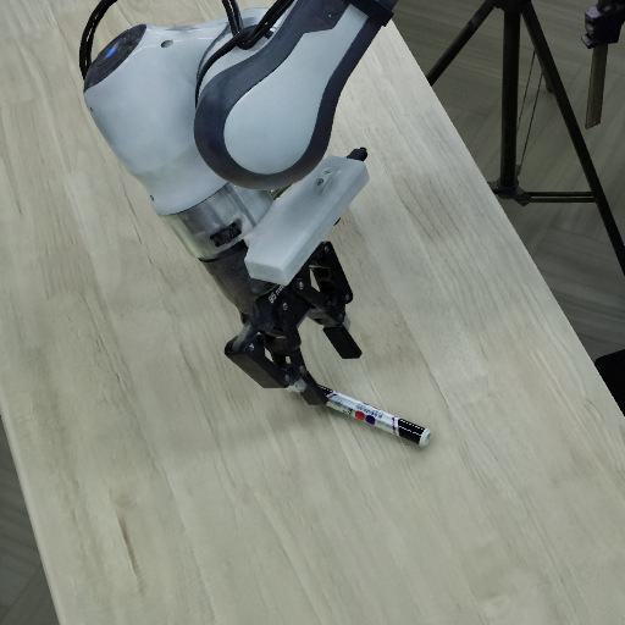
Operator: Distance, the spot at x=369, y=543 to the light stand at pixel x=510, y=50? Say it as you would aloud.
Robot: One hundred twelve centimetres.
Operator: Find out if the spot at x=84, y=202 is farther than 320 centimetres from the camera
Robot: No.
Operator: Of the light stand at pixel x=510, y=50 and the spot at x=510, y=617, which lies nearer to the camera?
Robot: The spot at x=510, y=617.
Operator: Guess how far the spot at x=72, y=421 is from the lens. Say it as you would aloud.
Robot: One hundred fifty-three centimetres.
Operator: the depth at the spot at x=369, y=543? Say it as you would aloud.
Robot: One hundred forty-three centimetres.
Operator: Distance, the spot at x=527, y=114 to the spot at x=510, y=617? Say it as you would aloud.
Robot: One hundred fifty-two centimetres.
Operator: Could you tell me how far apart the spot at x=408, y=285 and the spot at x=438, y=405 really are? Say it as you would aloud.
Robot: Fifteen centimetres.
Operator: Checking: how far is the spot at x=527, y=114 from my camera right now? Say it as you would aloud.
Robot: Two hundred seventy-eight centimetres.
